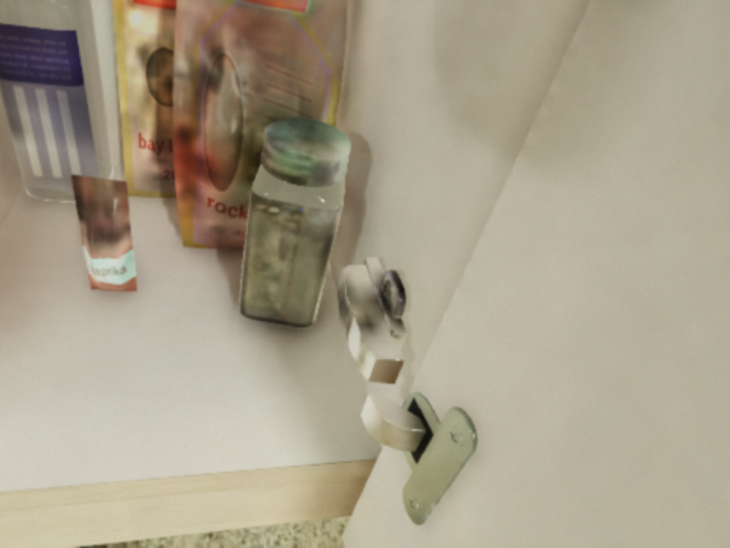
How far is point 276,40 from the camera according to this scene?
0.27m

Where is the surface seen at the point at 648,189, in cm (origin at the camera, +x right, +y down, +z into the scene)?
(5.3, -1.6, 9.7)

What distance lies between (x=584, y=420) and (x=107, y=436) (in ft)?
0.67

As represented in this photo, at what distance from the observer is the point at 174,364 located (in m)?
0.26

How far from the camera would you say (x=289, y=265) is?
265 mm

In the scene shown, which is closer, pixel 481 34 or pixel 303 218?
pixel 481 34

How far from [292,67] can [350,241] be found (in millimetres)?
107

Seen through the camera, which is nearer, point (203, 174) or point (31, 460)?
point (31, 460)

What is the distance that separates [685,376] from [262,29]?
258 millimetres

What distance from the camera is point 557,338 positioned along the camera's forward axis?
0.396ft

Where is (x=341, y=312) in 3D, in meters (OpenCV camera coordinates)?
(-0.012, 0.018, 0.229)

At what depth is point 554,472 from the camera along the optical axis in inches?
4.94

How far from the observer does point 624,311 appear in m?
0.10

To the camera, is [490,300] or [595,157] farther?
[490,300]

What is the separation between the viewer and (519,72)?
5.66 inches

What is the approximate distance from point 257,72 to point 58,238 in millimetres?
177

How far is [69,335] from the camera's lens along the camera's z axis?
0.26 m

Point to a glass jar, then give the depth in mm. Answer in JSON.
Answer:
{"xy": [285, 268], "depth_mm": 267}
